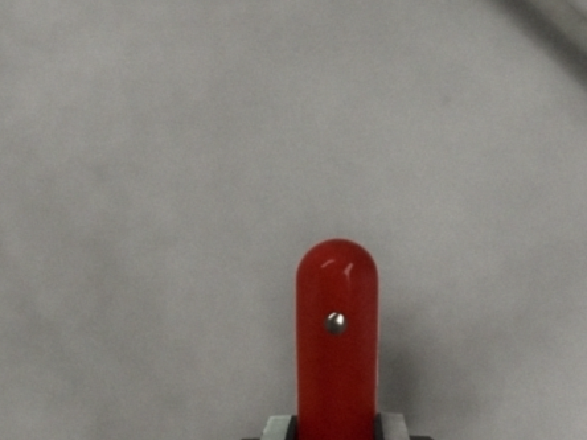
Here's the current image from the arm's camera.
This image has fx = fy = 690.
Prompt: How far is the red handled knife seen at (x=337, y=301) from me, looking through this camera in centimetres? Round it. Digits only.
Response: 14

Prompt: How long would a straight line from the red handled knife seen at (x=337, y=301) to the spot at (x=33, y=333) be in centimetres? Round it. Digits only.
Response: 11

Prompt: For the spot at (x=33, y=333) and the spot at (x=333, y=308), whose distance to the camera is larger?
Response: spot at (x=33, y=333)

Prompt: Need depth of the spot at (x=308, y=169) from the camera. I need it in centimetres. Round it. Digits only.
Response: 20

